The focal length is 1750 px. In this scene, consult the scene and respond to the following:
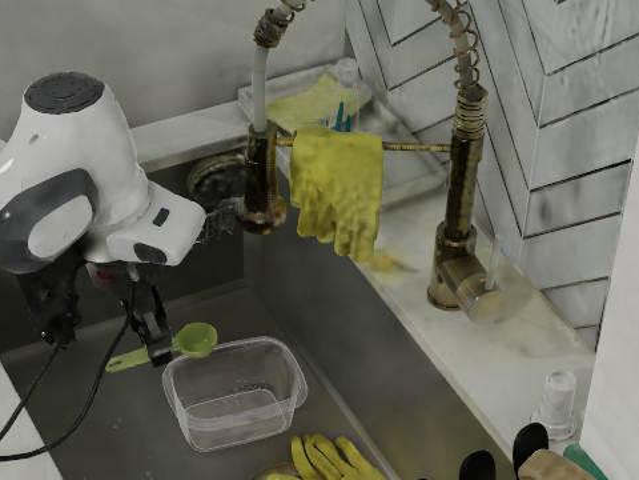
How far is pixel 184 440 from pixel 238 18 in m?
0.495

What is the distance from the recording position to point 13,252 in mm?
1498

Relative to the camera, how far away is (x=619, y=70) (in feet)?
5.312

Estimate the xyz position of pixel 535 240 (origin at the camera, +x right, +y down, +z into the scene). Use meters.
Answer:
(0.230, 0.001, 1.854)

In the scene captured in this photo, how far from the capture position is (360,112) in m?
2.096

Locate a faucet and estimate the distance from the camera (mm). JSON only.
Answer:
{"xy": [461, 248], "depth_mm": 1796}

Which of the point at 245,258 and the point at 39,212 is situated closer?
the point at 39,212

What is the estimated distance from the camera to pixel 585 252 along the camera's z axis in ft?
5.801

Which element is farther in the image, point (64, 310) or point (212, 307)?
point (212, 307)

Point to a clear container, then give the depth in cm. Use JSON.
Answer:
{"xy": [213, 414], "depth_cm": 204.7}

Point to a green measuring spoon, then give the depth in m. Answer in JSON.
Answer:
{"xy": [204, 339], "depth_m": 1.792}

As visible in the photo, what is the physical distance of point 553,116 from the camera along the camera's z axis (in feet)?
5.744

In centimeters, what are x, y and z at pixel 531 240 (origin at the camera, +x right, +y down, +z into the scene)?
(22.7, 0.1, 186.2)

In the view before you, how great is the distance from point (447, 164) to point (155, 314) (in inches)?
17.76

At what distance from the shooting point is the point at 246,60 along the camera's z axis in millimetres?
2094

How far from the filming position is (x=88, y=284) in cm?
209.6

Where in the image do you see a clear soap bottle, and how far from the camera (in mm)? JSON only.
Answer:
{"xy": [342, 116], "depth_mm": 1990}

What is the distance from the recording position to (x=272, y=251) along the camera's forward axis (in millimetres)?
2141

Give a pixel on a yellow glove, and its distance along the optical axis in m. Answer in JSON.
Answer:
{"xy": [325, 170], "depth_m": 1.732}

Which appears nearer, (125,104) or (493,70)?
(493,70)

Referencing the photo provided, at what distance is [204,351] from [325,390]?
346 millimetres

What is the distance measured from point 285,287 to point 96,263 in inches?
20.87
